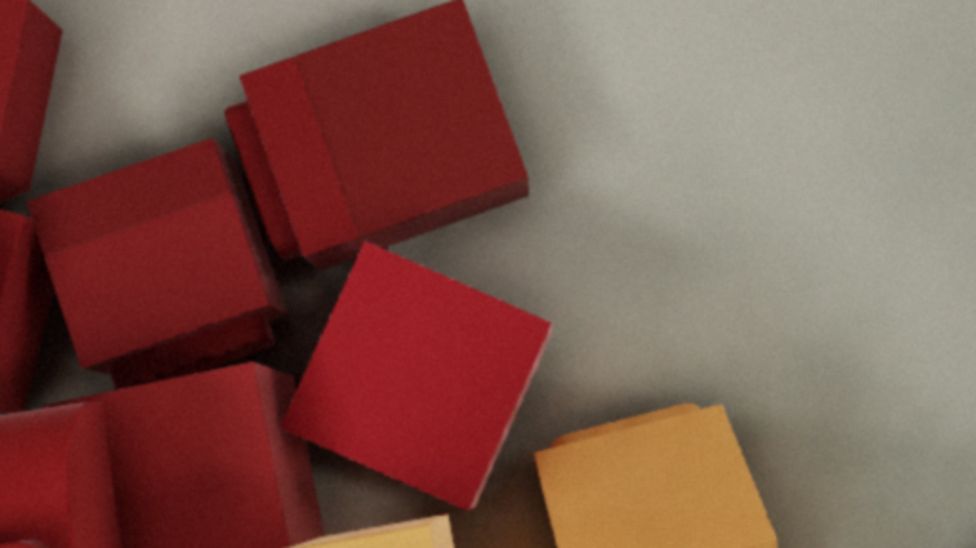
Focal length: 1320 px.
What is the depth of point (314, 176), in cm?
21.2
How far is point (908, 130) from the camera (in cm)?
23.0
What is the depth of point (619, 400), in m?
0.226
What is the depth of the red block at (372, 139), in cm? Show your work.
True size ≈ 4.3 cm
Endpoints: (249, 184), (498, 94)
Size in the image = √((498 - 249)² + (184 - 94)²) = 265 px
Depth = focal length · true size / size in the image = 1320 · 4.3 / 265 = 21.4 cm
